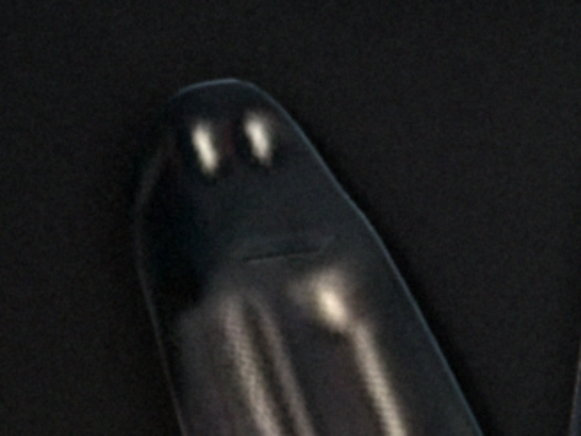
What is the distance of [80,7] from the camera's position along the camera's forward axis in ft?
1.338

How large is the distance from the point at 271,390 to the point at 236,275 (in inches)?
0.59

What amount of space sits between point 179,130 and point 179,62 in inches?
1.14

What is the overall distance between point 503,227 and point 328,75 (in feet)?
0.101

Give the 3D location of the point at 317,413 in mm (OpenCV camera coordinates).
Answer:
(3, 23, 374)

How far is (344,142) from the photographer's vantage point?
41.7 centimetres

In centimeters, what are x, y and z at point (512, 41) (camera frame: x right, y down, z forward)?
(3.0, -2.4, 43.7)

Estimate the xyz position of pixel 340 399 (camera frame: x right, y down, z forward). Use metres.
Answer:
(0.006, 0.021, 0.376)

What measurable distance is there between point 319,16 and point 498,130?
0.094ft

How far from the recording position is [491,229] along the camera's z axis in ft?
1.385

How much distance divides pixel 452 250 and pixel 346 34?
32 mm

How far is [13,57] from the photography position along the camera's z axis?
40.0cm

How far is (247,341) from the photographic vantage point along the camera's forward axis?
1.225ft

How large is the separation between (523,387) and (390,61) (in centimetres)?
4.7

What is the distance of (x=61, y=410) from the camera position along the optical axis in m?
0.383

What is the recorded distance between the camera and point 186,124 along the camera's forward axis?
1.260ft

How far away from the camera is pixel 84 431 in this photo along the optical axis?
1.257 ft

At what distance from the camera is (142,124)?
1.328 ft
